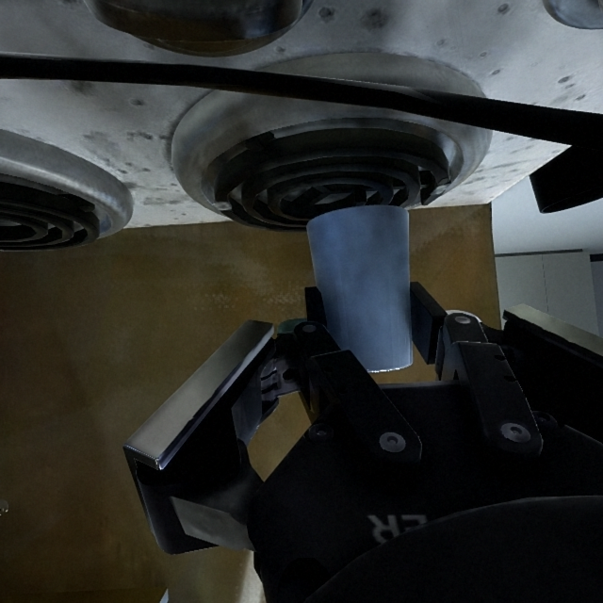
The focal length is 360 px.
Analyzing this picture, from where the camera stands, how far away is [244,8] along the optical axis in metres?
0.062

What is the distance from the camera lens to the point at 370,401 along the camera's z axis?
0.083 m

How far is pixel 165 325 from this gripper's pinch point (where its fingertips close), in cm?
13.9

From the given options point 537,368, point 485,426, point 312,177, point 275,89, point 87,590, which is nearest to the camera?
point 275,89

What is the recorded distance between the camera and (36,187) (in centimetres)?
15.7

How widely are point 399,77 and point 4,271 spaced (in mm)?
275

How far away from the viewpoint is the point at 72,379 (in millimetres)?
240

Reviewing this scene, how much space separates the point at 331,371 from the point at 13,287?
253 mm

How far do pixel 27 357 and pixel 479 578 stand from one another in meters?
0.288

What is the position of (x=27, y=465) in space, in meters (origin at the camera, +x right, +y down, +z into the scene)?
(-0.180, 0.108, 0.236)

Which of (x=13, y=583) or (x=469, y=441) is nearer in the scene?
(x=469, y=441)

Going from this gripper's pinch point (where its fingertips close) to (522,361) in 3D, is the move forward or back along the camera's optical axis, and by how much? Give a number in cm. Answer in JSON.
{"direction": "back", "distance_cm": 5.3}

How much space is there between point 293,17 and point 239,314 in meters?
0.187

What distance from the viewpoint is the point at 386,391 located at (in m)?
0.094

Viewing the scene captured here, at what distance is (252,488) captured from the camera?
2.99 inches

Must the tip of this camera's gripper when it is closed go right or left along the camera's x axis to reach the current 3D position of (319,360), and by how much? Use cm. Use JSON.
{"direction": "left", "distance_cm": 2.3}

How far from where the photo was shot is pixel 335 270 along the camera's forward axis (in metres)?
0.147

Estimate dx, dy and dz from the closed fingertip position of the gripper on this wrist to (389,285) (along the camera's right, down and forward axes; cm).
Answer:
(0.7, -0.5, -2.6)

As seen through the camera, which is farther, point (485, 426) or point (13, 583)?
point (13, 583)

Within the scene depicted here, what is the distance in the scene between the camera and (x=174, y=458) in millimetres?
78

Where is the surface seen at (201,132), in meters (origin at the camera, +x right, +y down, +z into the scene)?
(-0.033, -0.055, 0.118)

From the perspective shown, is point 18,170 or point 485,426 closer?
point 485,426

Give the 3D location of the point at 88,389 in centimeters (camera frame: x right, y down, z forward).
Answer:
(-14.2, 5.8, 23.9)

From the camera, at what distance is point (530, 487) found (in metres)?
0.068

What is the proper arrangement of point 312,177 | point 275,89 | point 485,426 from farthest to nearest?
1. point 312,177
2. point 485,426
3. point 275,89

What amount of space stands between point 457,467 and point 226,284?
0.634 feet

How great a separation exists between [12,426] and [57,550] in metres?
0.085
